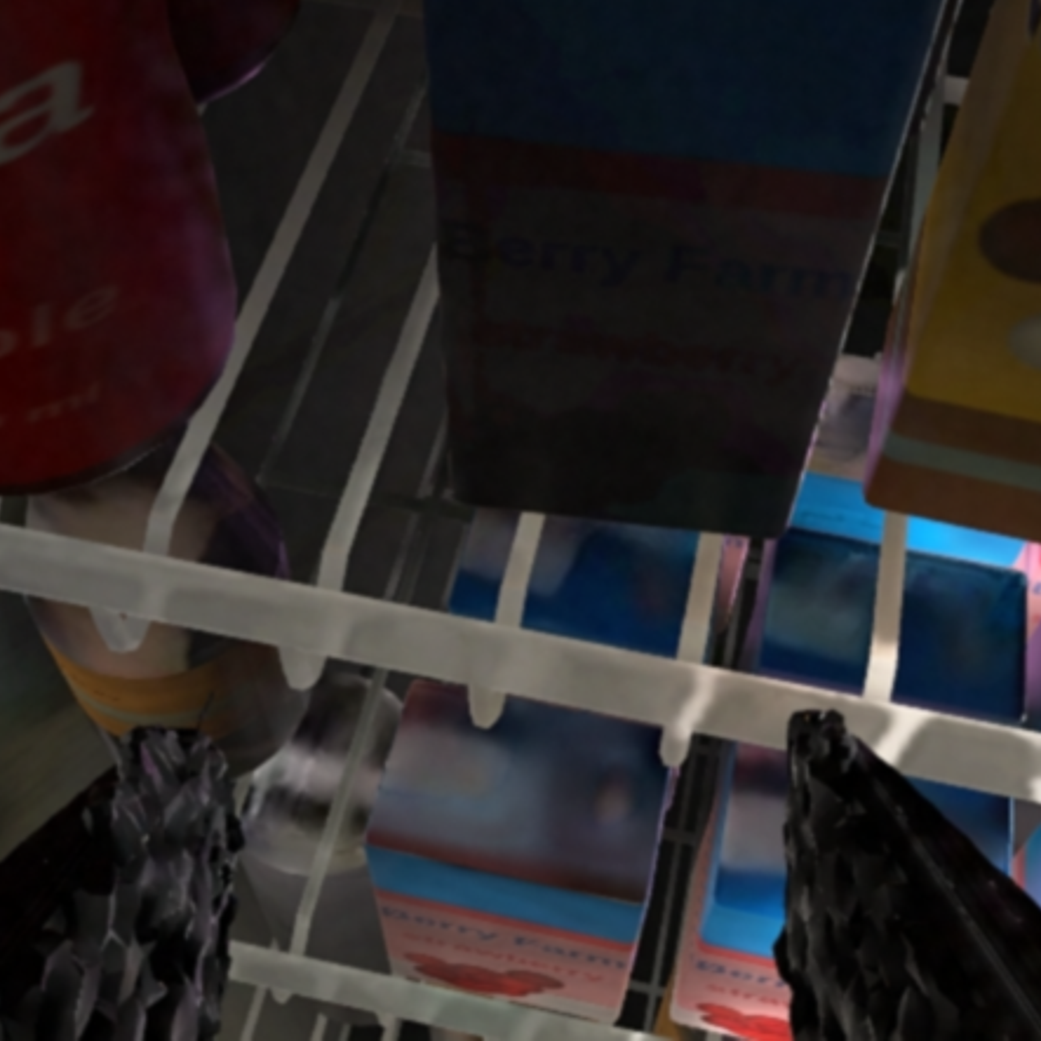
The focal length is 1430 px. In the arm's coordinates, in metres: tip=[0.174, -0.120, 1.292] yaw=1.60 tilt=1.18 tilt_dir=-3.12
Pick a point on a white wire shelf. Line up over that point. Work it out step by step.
White wire shelf: at (323, 974)
Going straight down, the gripper lands: below the image
Offset right in the image ≈ -0.035 m
Offset up in the image ≈ 0.039 m
Image right, in the arm's axes = (cos(yaw), sin(yaw)) = (cos(1.60), sin(1.60)) = (-0.029, 1.000)
Image up, in the arm's axes = (-sin(yaw), cos(yaw)) = (-1.000, -0.029)
Move = offset right × image right + offset up × image up = -0.035 × (-0.029, 1.000) + 0.039 × (-1.000, -0.029) = (-0.038, -0.036) m
New position = tip + move = (0.174, -0.120) + (-0.038, -0.036) = (0.136, -0.156) m
Distance to move = √((-0.038)² + (-0.036)²) = 0.052 m
Lined up already (within 0.02 m)? 0.052 ≥ 0.02, so no
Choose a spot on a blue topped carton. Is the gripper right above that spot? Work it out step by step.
Blue topped carton: at (553, 818)
Going straight down, the gripper lands: below the image
Offset right in the image ≈ 0.007 m
Offset up in the image ≈ 0.046 m
Image right, in the arm's axes = (cos(yaw), sin(yaw)) = (cos(1.60), sin(1.60)) = (-0.029, 1.000)
Image up, in the arm's axes = (-sin(yaw), cos(yaw)) = (-1.000, -0.029)
Move = offset right × image right + offset up × image up = 0.007 × (-0.029, 1.000) + 0.046 × (-1.000, -0.029) = (-0.046, 0.006) m
New position = tip + move = (0.174, -0.120) + (-0.046, 0.006) = (0.128, -0.114) m
Distance to move = √((-0.046)² + 0.006²) = 0.046 m
Lined up (within 0.02 m)? 0.046 ≥ 0.02, so no
